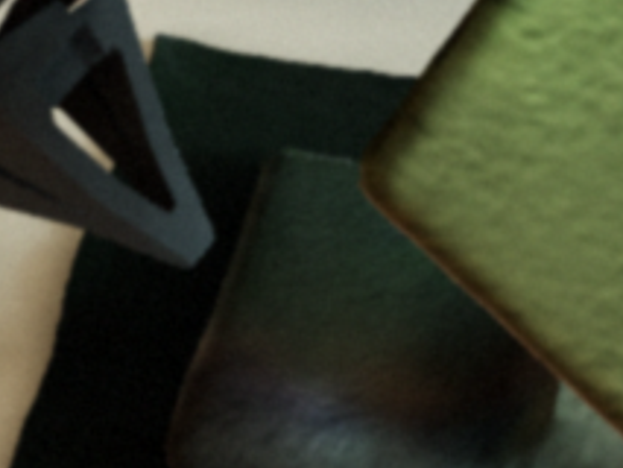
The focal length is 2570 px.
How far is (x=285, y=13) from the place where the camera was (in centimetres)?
89.8

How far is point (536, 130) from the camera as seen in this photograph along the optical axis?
0.527 m

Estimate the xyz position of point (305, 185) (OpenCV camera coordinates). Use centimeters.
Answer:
(-0.2, -1.5, 78.5)

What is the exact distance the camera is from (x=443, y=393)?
712 mm

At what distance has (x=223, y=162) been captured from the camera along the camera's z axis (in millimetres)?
826

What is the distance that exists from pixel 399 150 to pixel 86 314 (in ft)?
0.845

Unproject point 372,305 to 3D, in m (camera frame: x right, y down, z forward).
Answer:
(0.018, 0.021, 0.741)

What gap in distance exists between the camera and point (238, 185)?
81.8cm

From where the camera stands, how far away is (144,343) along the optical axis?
29.90 inches

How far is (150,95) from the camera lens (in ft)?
2.391

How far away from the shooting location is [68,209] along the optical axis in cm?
71.1

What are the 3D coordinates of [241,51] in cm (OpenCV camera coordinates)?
(-2.4, -6.3, 87.9)

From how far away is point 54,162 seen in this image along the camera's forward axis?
0.695m
